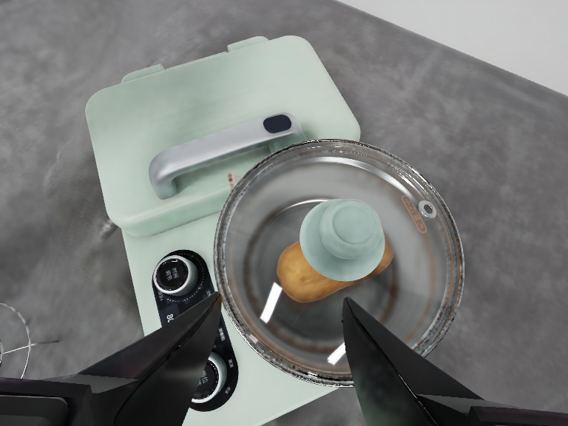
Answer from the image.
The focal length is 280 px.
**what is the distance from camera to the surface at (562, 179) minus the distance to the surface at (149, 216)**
~10.9 centimeters

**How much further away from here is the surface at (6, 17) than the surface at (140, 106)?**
~17.4 centimeters

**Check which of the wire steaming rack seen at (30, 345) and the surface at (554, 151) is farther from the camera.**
The surface at (554, 151)

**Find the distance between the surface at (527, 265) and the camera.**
~32.1 centimeters

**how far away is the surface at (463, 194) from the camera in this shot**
~35.1 centimeters

